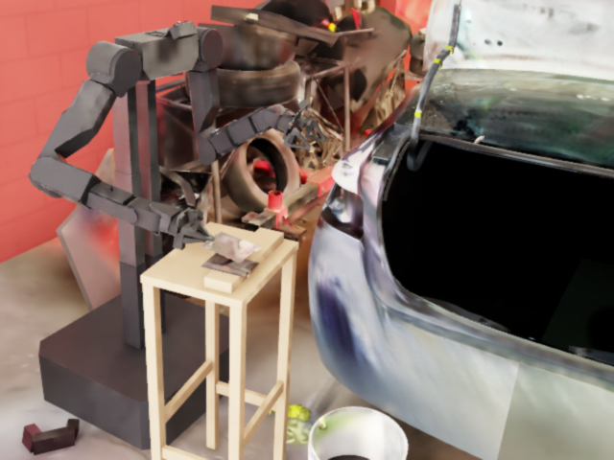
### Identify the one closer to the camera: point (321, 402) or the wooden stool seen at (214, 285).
The wooden stool seen at (214, 285) sits closer.

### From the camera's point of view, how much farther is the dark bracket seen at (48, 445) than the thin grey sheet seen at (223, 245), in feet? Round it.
By about 2 feet.

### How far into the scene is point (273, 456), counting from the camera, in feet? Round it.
Somewhere near 8 feet.

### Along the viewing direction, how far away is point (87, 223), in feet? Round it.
I'd say 10 feet.

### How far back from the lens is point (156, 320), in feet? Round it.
Somewhere near 6 feet.

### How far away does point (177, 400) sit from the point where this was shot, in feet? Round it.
7 feet.

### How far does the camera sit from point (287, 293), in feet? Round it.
Point (287, 293) sits about 7 feet away.

